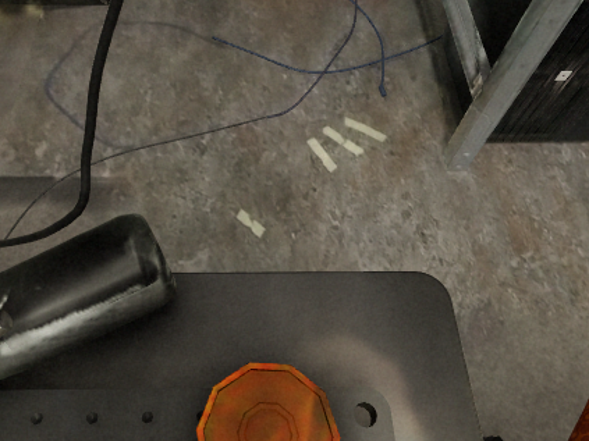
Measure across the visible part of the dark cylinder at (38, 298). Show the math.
Actual size ≈ 4.8 cm
Edges: (21, 261), (65, 353)
Size in the image = √((65 - 21)² + (353 - 261)²) = 102 px
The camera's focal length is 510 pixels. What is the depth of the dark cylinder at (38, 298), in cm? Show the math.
Distance = focal length · actual size / size in the image = 510 · 4.8 / 102 = 24.0 cm
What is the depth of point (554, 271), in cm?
109.1
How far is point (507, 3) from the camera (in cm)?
108.3
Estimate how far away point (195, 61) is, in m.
1.392
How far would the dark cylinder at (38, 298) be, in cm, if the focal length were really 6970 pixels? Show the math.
Distance = focal length · actual size / size in the image = 6970 · 4.8 / 102 = 328.0 cm
